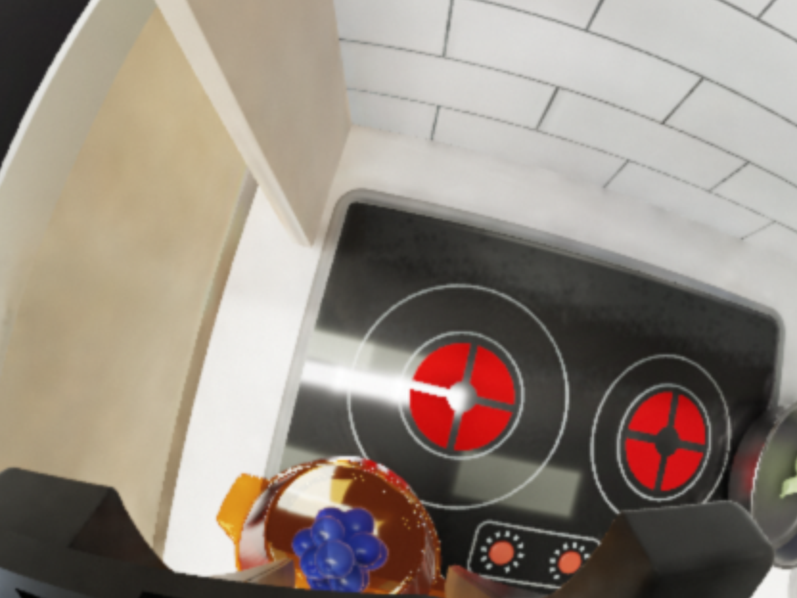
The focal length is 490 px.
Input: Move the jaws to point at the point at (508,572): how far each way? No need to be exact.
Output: Right 6 centimeters, down 6 centimeters.
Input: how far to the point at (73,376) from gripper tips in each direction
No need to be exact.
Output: Left 10 centimeters, up 6 centimeters, forward 2 centimeters.
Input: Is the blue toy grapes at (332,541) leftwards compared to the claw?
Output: Yep.
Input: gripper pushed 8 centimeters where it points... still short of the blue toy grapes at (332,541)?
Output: Nope.
